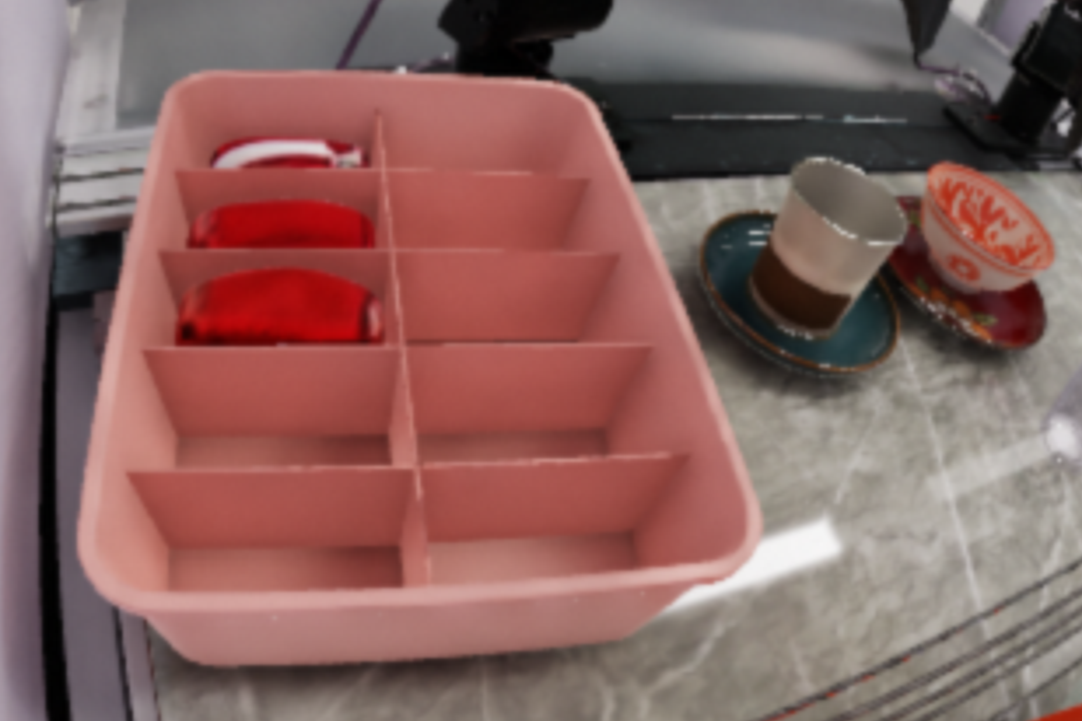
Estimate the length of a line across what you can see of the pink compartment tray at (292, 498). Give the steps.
Real size ≈ 24.1 cm
Edges: (102, 367), (706, 367)
Size in the image = 706 - 102 = 604 px
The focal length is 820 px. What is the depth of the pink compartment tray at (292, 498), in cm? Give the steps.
Distance from the camera = focal length × real size / size in the image = 820 × 24.1 / 604 = 32.7 cm
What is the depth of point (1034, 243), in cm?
50.9
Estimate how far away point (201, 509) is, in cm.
30.8
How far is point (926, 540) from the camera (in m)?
0.387
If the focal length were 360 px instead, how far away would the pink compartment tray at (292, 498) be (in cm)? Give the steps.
Distance from the camera = focal length × real size / size in the image = 360 × 24.1 / 604 = 14.4 cm
